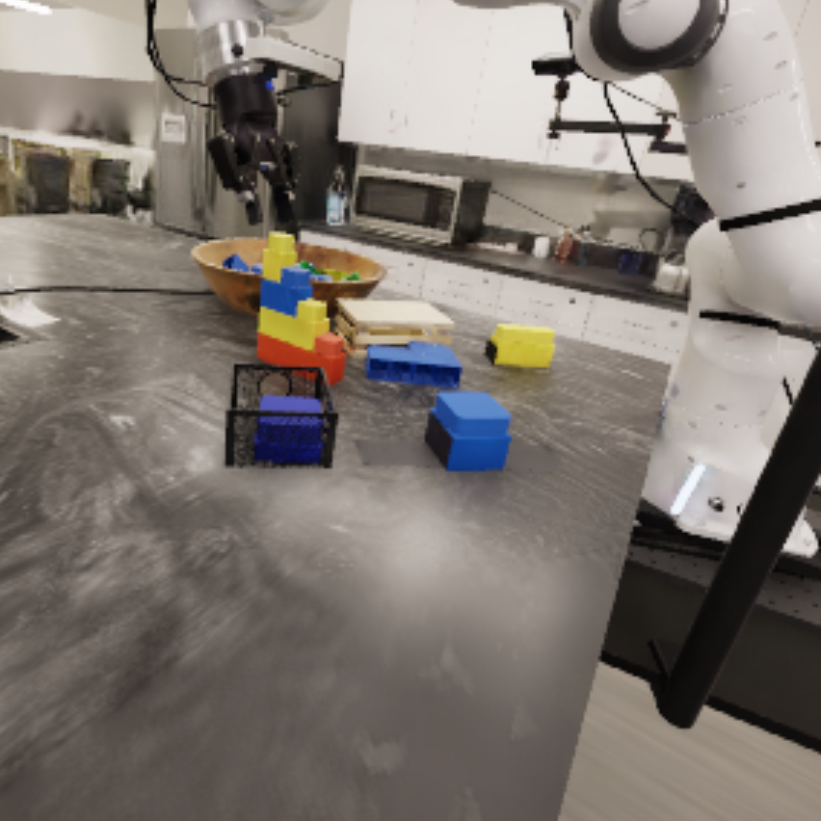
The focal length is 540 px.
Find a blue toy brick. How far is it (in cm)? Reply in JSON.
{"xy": [484, 423], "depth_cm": 52.5}
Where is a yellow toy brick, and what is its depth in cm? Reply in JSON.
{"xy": [302, 325], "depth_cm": 69.3}
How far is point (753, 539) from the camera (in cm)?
45.2
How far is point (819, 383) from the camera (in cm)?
40.5
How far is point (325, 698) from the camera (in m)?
0.299
